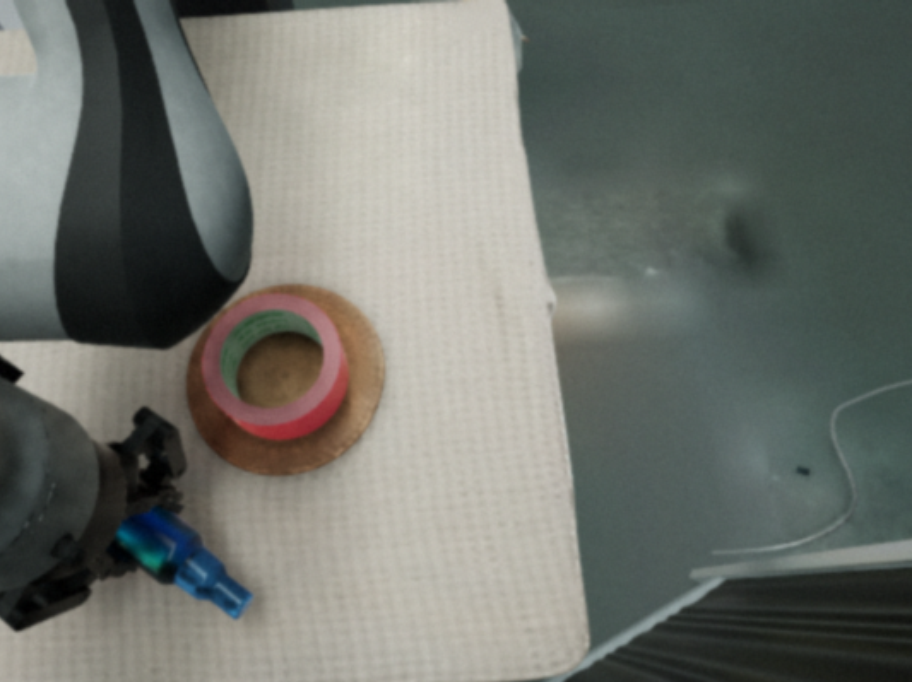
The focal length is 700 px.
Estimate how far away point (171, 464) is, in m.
0.43
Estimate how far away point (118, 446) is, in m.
0.40
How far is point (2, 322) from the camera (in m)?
0.24
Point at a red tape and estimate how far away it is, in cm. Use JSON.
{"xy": [218, 352], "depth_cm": 50.9}
